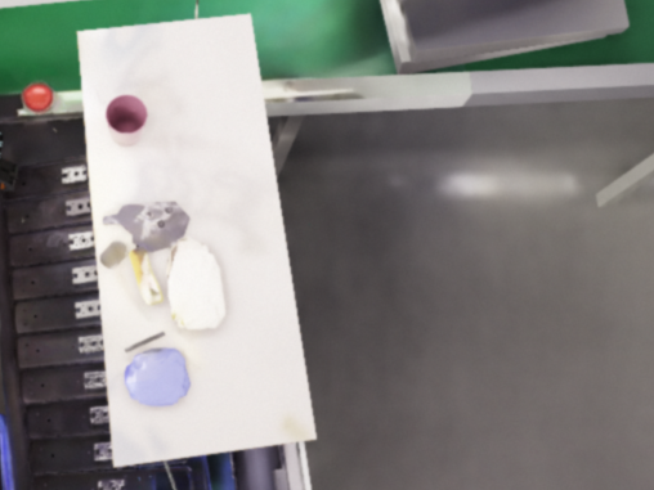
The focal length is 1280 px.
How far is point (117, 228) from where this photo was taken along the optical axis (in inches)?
89.73

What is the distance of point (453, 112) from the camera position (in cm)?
381.2

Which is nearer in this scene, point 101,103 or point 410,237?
point 101,103

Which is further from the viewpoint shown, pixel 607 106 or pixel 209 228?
pixel 607 106

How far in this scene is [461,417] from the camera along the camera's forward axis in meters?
3.620

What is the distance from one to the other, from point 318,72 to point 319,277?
83.8 centimetres

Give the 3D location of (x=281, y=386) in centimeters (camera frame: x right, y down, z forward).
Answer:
(-8.1, 24.8, 226.5)

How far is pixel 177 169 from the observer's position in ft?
7.609

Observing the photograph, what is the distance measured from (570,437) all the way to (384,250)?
730 mm

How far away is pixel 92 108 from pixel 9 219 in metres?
0.555

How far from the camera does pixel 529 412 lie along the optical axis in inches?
143.80

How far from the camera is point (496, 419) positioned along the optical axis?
11.920 feet

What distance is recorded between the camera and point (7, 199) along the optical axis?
277.4cm

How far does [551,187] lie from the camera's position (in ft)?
12.491

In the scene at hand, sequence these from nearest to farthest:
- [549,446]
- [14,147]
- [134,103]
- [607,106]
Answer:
[134,103], [14,147], [549,446], [607,106]

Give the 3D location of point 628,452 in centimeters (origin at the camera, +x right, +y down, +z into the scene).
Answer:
(83.4, 57.3, 367.2)

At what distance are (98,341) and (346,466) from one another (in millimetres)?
1090
